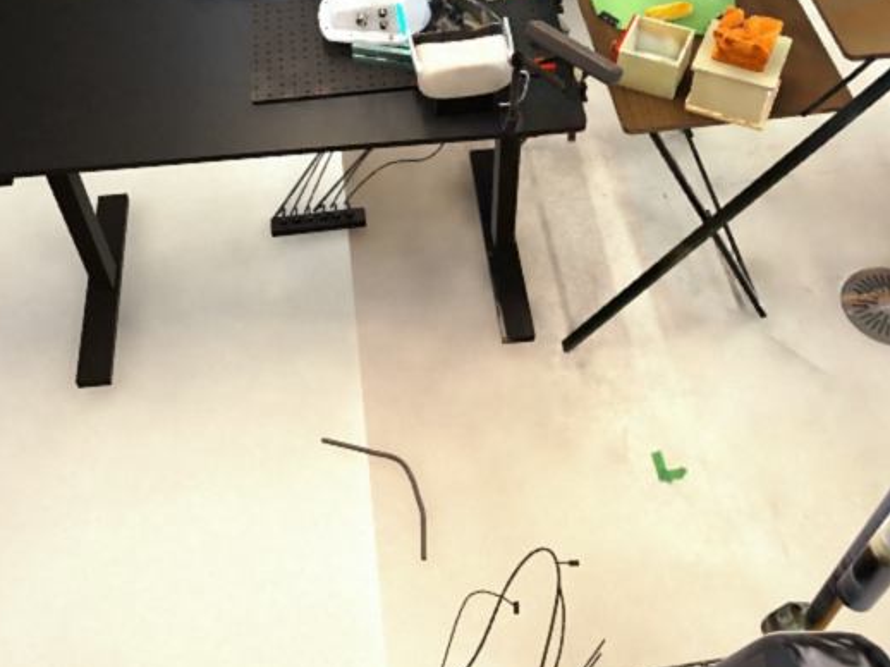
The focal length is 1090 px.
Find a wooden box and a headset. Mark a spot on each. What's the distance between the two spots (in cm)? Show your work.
Wooden box: at (744, 95), depth ≈ 199.1 cm
Headset: at (490, 69), depth ≈ 196.2 cm
Offset in the image plane ≈ 47.1 cm
Depth offset = 199.1 − 196.2 = 2.9 cm
Total distance = √(offset in the image plane² + depth offset²) = √(47.1² + 2.9²) = 47.2 cm
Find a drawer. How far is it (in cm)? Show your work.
Pixel: (650, 47)
Opposite edges: (612, 45), (687, 65)
Span in pixels = √((687 − 612)² + (65 − 45)²) = 78 px
Real span ≈ 14.9 cm
Depth = focal length × real span ÷ span in pixels = 1090 × 14.9 ÷ 78 = 208.2 cm
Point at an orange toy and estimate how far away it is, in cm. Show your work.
Pixel: (749, 47)
Opposite edges: (715, 31), (773, 48)
Span in pixels = √((773 − 715)² + (48 − 31)²) = 60 px
Real span ≈ 10.5 cm
Depth = focal length × real span ÷ span in pixels = 1090 × 10.5 ÷ 60 = 190.8 cm
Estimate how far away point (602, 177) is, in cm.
291.5
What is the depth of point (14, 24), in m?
2.315
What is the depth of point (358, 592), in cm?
222.2
